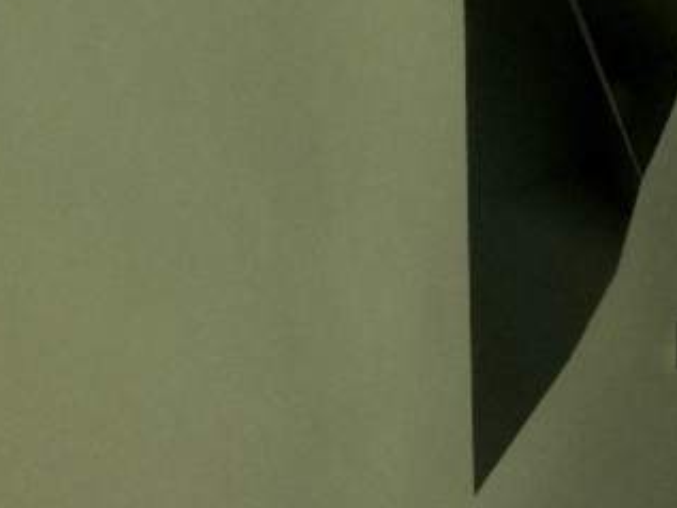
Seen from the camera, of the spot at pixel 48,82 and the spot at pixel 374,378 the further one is the spot at pixel 374,378.
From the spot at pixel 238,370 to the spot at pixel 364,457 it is eighteen millimetres.
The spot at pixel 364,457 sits ninety-eight millimetres from the camera.
